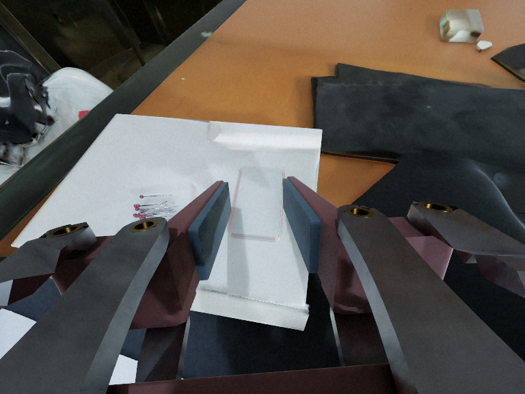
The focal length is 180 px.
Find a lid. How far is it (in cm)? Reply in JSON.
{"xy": [260, 189], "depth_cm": 12.2}
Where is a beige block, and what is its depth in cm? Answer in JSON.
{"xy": [463, 25], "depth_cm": 35.2}
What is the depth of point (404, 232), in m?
0.041
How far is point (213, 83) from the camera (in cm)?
30.7
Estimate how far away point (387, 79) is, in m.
0.297
